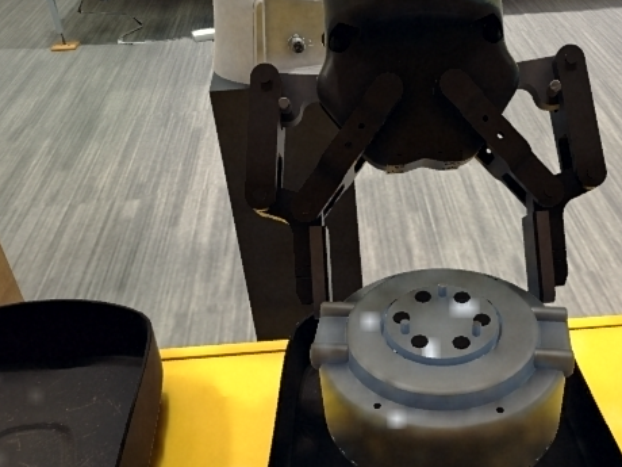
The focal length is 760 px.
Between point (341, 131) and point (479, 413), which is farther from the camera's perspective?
point (341, 131)

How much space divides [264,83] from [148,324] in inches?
5.87

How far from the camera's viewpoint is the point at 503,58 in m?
0.307

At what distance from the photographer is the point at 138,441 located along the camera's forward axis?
13.34 inches

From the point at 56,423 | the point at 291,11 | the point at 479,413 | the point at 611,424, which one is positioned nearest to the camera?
the point at 479,413

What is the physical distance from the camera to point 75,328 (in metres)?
0.430

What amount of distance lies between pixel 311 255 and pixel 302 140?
52.4 cm

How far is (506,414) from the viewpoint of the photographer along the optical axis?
247 millimetres

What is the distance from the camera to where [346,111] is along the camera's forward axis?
0.310 metres

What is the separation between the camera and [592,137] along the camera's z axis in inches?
11.81

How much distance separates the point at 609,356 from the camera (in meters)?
0.401

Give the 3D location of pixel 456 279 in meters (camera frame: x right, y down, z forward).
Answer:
(0.059, 0.018, 0.300)

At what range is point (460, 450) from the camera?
0.812ft

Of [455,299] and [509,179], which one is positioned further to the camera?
[509,179]

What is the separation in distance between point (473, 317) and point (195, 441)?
177 mm

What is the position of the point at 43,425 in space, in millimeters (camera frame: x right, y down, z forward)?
(-136, 99, 399)

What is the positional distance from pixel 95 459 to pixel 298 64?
0.505 metres
